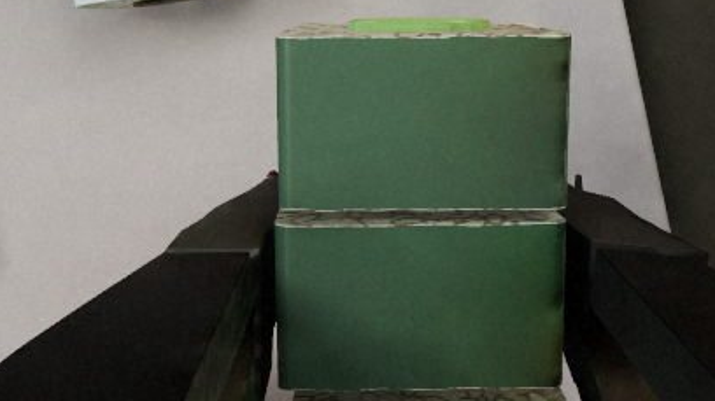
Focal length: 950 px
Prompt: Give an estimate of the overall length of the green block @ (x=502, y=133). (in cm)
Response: 3.5 cm

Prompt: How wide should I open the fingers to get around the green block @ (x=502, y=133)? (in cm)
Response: 2.4 cm

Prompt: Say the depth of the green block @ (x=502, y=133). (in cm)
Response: 11.3 cm

